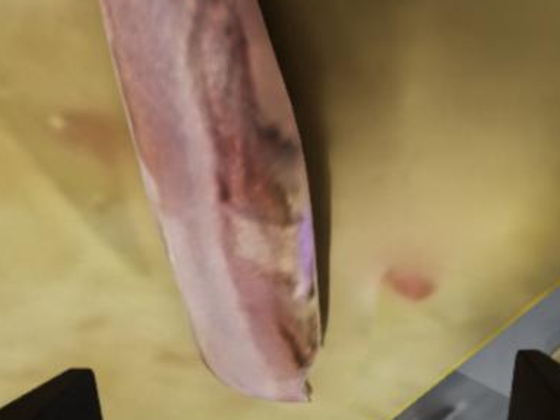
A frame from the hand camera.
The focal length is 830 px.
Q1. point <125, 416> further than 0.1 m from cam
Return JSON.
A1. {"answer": true}

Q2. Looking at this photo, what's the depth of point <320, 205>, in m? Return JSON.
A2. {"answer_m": 0.180}

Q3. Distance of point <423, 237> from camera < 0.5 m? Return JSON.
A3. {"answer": true}

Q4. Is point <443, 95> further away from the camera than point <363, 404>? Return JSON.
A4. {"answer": false}

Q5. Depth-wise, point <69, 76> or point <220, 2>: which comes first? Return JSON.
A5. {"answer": "point <220, 2>"}

